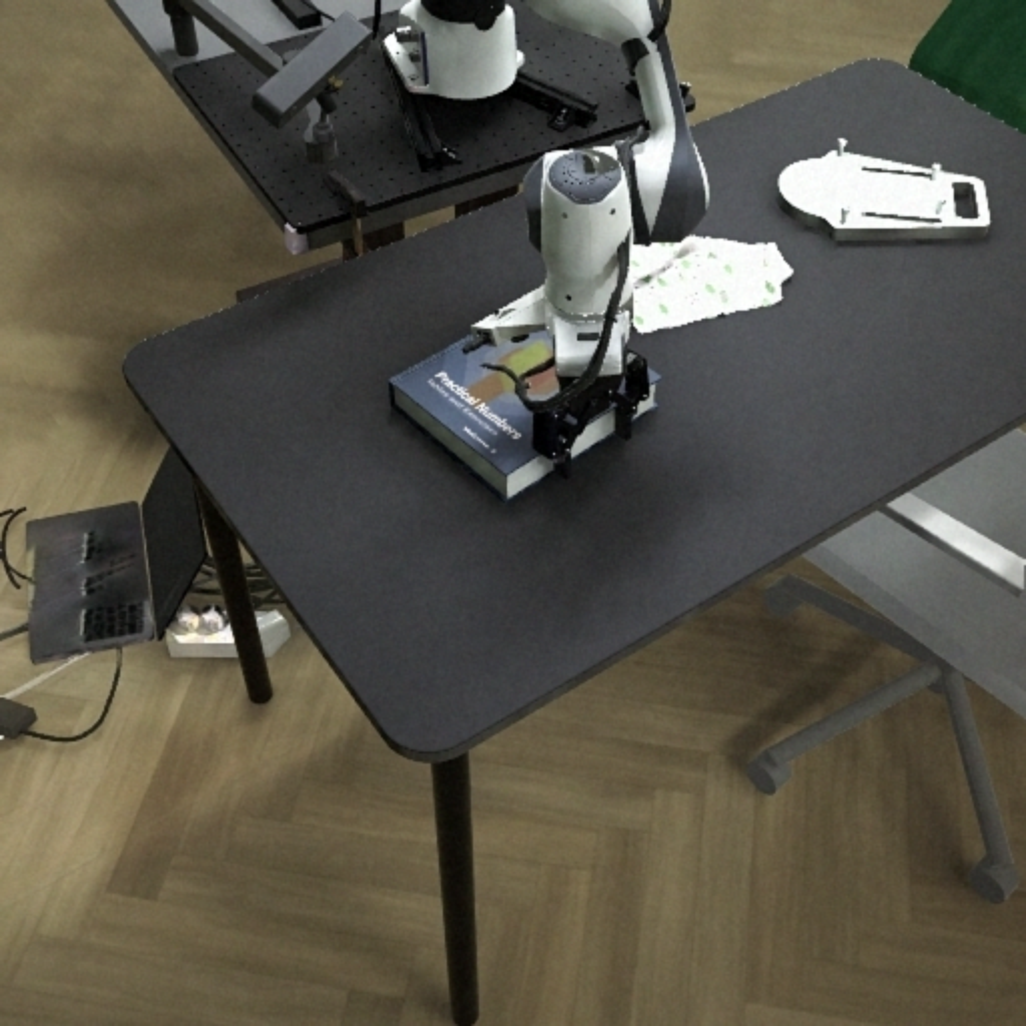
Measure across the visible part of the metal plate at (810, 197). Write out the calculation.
True size ≈ 28.8 cm
Opposite edges: (775, 189), (985, 189)
Apparent size = 985 - 775 = 210 px
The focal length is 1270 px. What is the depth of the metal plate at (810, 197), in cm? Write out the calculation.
Depth = focal length × true size / apparent size = 1270 × 28.8 / 210 = 174.2 cm
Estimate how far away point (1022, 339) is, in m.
1.56
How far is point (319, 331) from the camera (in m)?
1.56
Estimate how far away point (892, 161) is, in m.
1.82
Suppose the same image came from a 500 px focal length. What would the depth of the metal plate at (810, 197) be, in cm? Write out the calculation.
Depth = focal length × true size / apparent size = 500 × 28.8 / 210 = 68.6 cm
